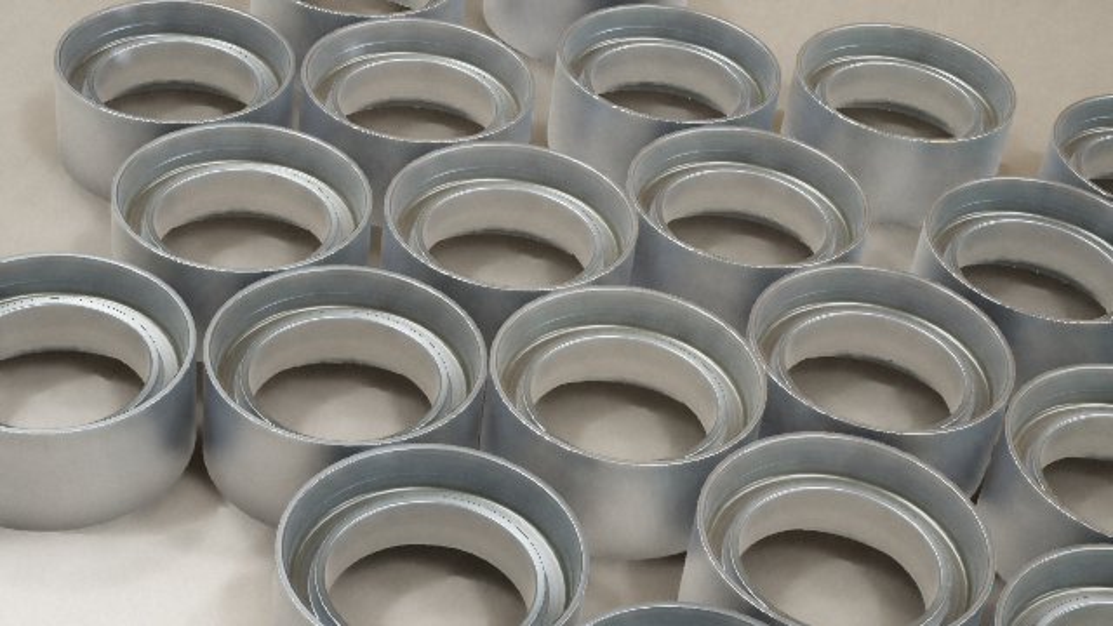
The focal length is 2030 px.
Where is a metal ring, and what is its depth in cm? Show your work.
Location: (527, 536)
Endpoints: (276, 534), (583, 534)
Size in the image = 583 − 276 = 307 px
True size ≈ 6.9 cm
Distance from the camera = focal length × true size ÷ size in the image = 2030 × 6.9 ÷ 307 = 45.6 cm
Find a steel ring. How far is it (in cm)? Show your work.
Location: (858, 496)
Endpoints: (692, 528), (989, 528)
Size in the image = 989 − 692 = 297 px
True size ≈ 7.2 cm
Distance from the camera = focal length × true size ÷ size in the image = 2030 × 7.2 ÷ 297 = 49.2 cm
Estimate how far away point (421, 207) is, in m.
0.574
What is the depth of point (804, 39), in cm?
71.5
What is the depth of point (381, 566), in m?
0.491
